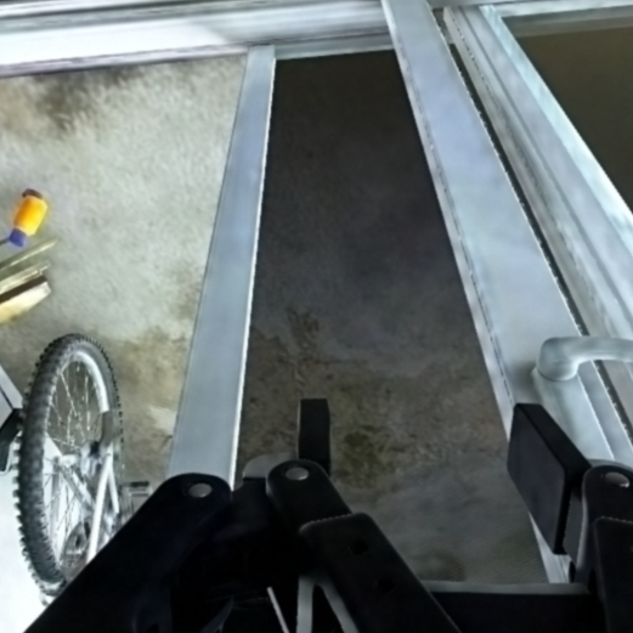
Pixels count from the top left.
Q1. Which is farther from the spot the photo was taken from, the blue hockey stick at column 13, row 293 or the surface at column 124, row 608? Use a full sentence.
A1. Checking the blue hockey stick at column 13, row 293 against the surface at column 124, row 608, the farther from the camera turns out to be the blue hockey stick at column 13, row 293.

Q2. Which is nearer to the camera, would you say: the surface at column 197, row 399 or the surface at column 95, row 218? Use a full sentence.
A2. For the surface at column 197, row 399 versus the surface at column 95, row 218, closer to the camera is the surface at column 197, row 399.

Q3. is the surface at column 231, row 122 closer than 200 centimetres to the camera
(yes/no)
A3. yes

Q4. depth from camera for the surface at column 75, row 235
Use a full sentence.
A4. As far as I can tell, the surface at column 75, row 235 is 152.3 centimetres from the camera.

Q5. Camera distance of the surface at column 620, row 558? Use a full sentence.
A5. The estimated depth of the surface at column 620, row 558 from the camera is 9.0 centimetres.

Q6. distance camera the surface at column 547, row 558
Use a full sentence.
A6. Seen from the camera, the surface at column 547, row 558 lies at a depth of 31.5 centimetres.

